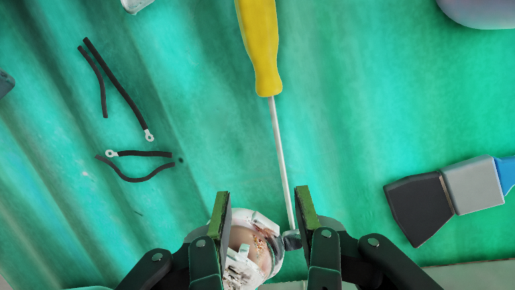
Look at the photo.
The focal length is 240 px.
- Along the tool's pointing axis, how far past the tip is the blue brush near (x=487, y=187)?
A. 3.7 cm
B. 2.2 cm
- A.
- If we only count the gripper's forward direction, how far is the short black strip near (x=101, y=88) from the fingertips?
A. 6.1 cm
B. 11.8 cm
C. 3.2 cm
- B.
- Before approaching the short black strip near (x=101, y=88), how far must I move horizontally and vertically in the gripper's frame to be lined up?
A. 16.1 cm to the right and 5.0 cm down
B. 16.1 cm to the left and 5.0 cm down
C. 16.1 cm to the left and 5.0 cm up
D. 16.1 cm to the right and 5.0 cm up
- C.
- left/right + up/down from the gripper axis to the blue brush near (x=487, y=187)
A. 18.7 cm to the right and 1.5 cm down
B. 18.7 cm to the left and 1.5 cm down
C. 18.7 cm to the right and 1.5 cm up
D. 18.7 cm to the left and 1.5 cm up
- A.
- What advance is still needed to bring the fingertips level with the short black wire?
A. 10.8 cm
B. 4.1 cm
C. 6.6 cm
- A.
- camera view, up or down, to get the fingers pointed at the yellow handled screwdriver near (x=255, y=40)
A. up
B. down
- A.
